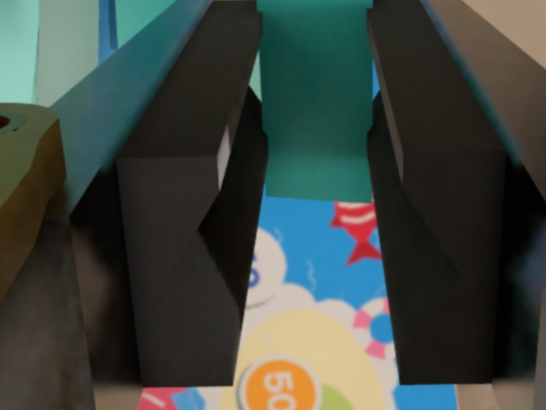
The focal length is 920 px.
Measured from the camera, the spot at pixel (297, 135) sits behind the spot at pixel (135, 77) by 40 mm.
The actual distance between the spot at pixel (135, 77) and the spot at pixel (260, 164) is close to 31 mm.
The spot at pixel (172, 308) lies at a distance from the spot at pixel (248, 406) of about 172 mm.
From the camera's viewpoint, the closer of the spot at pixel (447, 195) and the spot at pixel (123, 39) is the spot at pixel (447, 195).
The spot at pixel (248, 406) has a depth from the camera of 239 mm.
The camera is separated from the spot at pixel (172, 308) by 73 mm.
